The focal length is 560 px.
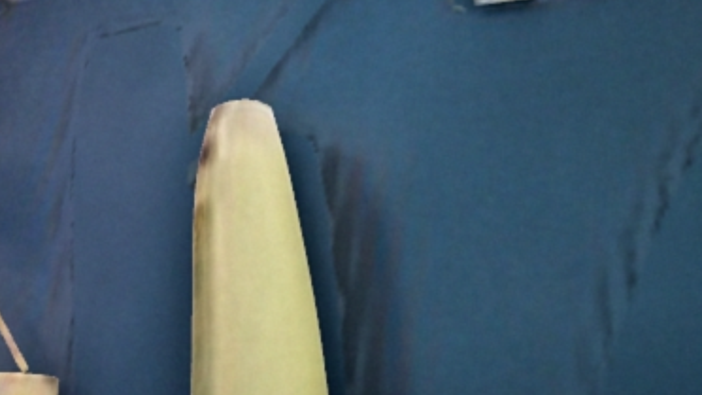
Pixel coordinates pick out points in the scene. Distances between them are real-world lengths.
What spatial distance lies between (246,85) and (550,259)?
0.08 meters

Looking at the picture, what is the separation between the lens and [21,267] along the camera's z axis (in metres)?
0.14

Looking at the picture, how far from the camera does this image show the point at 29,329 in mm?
133

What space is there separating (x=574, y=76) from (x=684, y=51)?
2.2 centimetres

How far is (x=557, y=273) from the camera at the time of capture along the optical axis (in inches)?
5.00

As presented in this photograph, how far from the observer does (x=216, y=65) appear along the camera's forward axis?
0.15 metres

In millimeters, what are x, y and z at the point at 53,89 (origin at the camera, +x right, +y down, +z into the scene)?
(-93, -34, 159)

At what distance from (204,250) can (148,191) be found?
1.53 inches

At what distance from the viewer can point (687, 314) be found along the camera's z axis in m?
0.12

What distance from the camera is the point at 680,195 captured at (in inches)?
5.13

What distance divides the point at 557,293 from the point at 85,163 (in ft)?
0.40

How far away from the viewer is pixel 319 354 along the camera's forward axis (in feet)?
0.37

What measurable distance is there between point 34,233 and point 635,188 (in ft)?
0.47

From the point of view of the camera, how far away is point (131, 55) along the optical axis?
6.28 inches

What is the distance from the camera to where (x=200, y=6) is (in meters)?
0.16

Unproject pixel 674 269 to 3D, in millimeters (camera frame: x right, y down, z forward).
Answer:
(59, 14, 126)

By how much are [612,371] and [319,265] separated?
5.9cm

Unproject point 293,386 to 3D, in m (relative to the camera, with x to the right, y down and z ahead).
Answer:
(-0.012, 0.035, 0.105)
